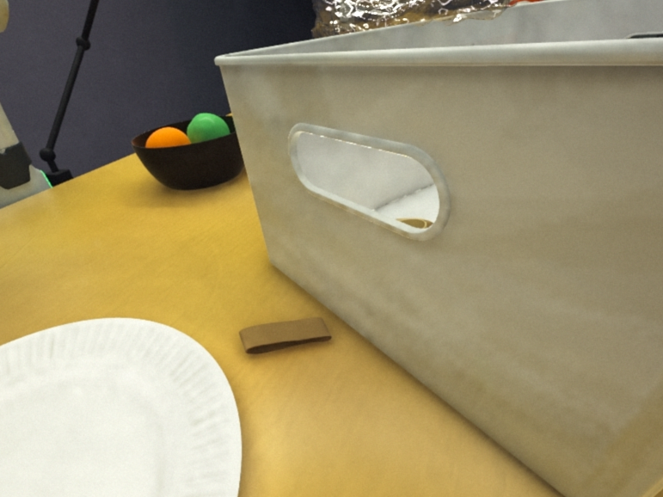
the surface at (305, 371) distance from viewpoint: 216 mm.
lens-to-rubber band at (314, 328) distance: 234 mm.
point-to-point distance the surface at (101, 404)–the rubber band at (314, 328): 134 mm.
distance the surface at (557, 66) to the surface at (357, 391): 166 mm.
farther one between the surface at (621, 20) and the surface at (345, 451): The surface at (621, 20).
the surface at (101, 404) camera distance: 196 mm.
